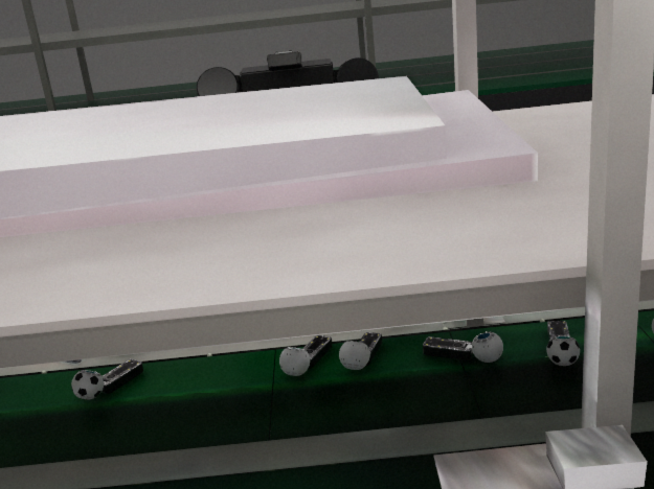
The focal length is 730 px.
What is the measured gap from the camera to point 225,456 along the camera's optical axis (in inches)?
53.61

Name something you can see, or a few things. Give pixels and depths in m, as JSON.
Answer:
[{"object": "soccer ball fan", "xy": [117, 378], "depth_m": 1.615}]

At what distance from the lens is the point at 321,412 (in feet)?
4.81

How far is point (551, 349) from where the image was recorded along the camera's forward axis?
4.952 ft

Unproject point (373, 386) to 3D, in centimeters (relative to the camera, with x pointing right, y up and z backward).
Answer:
(9.6, -29.6, -153.4)

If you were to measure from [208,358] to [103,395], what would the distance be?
246 mm

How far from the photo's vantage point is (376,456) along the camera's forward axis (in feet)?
4.32

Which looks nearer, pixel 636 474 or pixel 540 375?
pixel 636 474

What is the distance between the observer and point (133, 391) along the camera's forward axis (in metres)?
1.61

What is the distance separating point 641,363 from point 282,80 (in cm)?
119.6

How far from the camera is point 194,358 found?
67.57 inches

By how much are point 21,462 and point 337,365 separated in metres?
0.66

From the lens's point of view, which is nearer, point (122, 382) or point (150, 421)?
point (150, 421)

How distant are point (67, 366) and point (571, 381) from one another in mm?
1138

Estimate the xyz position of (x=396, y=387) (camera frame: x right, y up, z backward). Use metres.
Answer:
(0.143, -0.296, -1.521)

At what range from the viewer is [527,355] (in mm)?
1582

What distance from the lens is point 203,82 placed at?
208.7cm

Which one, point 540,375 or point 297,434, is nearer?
point 297,434
